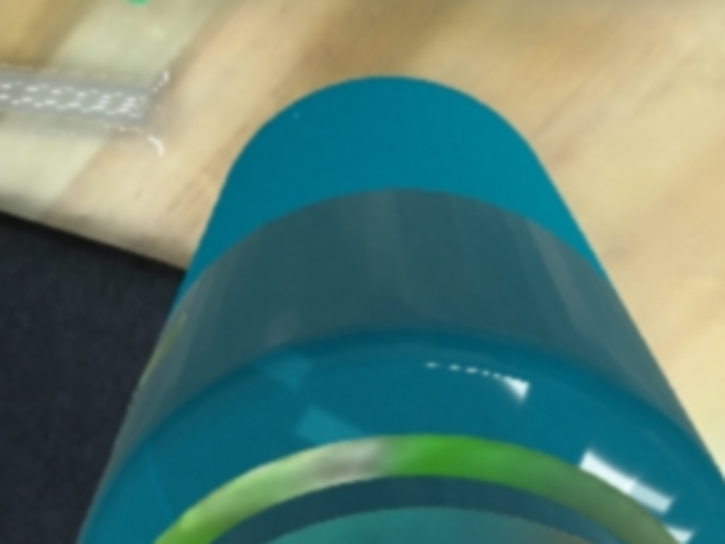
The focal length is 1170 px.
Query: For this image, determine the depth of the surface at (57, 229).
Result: 346 millimeters
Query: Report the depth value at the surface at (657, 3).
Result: 331 millimeters
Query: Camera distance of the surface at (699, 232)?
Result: 353 millimeters
